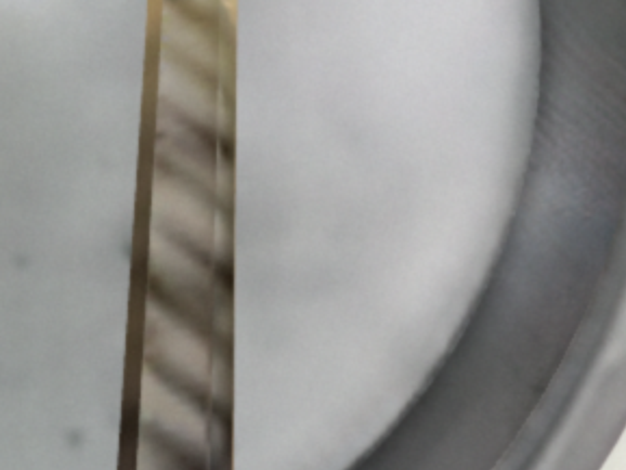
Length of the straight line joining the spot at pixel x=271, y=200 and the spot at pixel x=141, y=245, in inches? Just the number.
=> 3.8
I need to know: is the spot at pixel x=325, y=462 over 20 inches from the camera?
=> Nope
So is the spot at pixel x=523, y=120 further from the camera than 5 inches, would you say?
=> Yep
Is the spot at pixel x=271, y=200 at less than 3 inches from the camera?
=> Nope
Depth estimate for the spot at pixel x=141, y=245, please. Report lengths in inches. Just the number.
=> 3.3
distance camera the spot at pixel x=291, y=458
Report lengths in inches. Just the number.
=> 7.2
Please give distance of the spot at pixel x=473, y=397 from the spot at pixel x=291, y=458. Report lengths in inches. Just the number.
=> 1.2
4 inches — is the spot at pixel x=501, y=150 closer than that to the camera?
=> Nope
